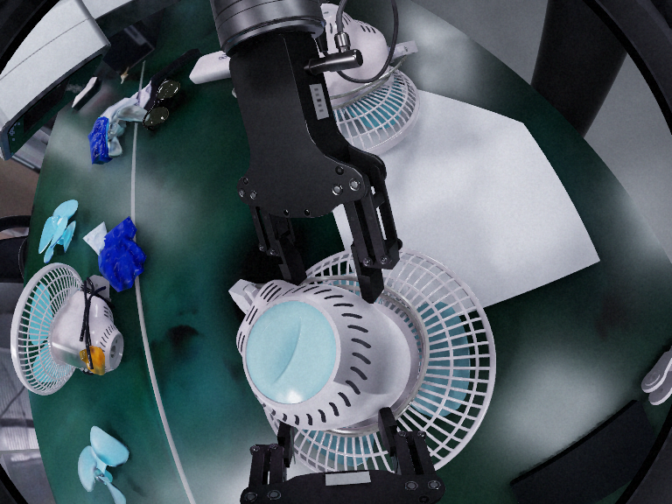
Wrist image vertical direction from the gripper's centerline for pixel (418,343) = up
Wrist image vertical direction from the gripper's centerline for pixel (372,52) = up
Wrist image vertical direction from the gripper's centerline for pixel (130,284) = up
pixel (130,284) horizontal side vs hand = left
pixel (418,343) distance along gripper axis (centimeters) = 5.9
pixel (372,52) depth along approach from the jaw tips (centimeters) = 15.1
